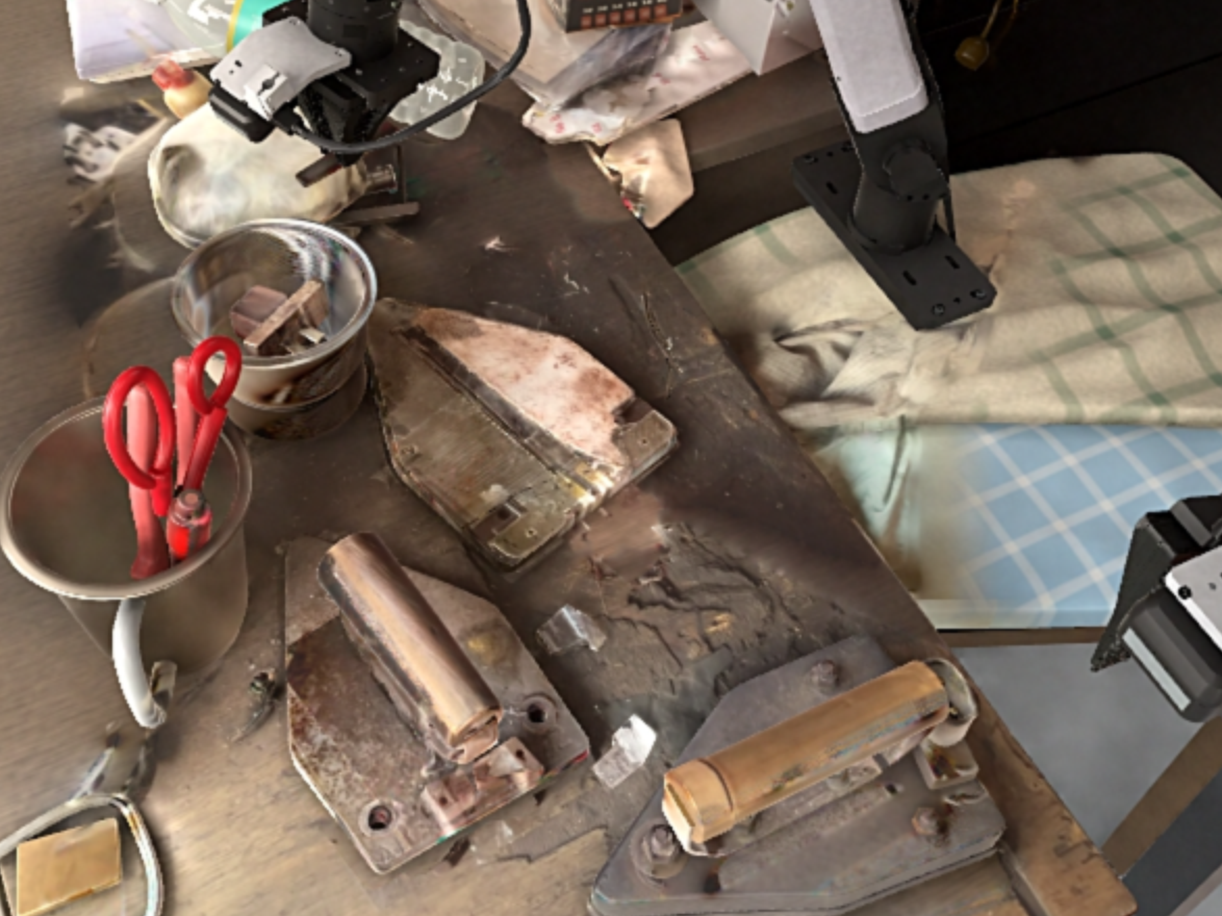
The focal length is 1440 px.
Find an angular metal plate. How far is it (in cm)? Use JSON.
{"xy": [502, 415], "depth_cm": 102.5}
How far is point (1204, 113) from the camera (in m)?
1.434
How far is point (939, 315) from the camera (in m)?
1.090
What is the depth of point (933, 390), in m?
1.145
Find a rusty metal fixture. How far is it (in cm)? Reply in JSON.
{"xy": [461, 685], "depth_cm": 80.7}
